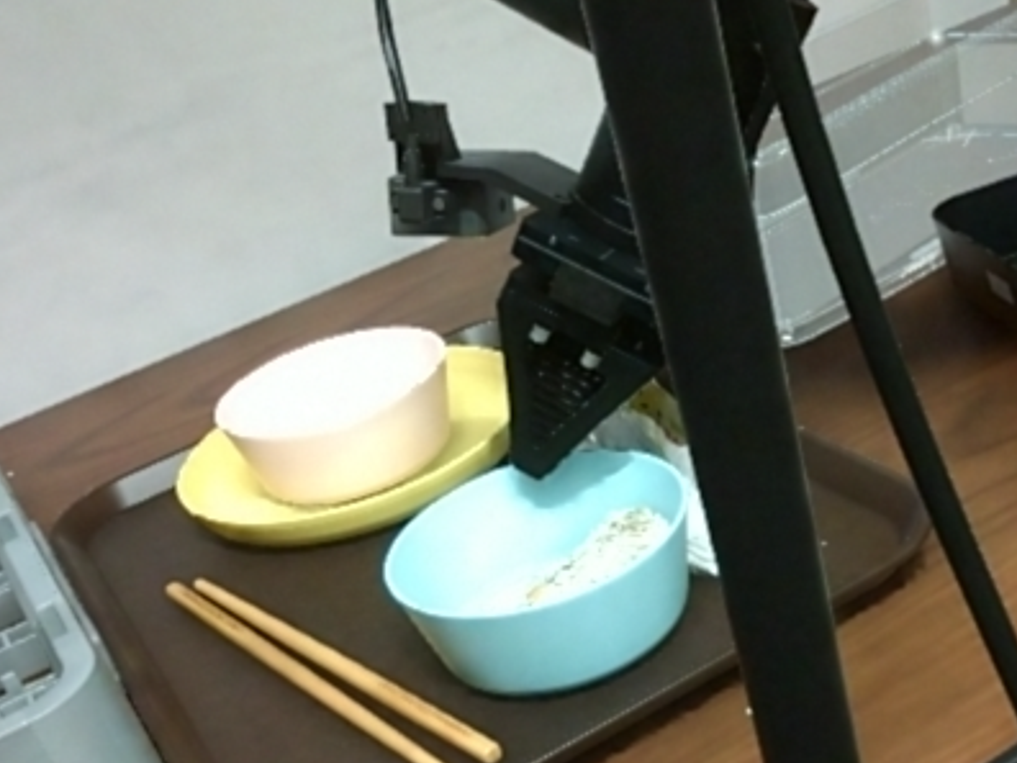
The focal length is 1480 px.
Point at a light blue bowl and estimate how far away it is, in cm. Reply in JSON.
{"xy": [473, 566], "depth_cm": 61.2}
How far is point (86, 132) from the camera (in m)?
0.939
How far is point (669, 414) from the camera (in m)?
0.703
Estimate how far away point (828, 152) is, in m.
0.253
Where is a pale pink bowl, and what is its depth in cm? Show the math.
Position in the image: (371, 438)
Edges: (239, 453), (446, 384)
Size in pixels = sqrt((446 - 239)^2 + (453 - 384)^2) = 218 px
True size: about 10.5 cm
Depth = focal length * true size / size in pixels = 1480 * 10.5 / 218 = 71.3 cm
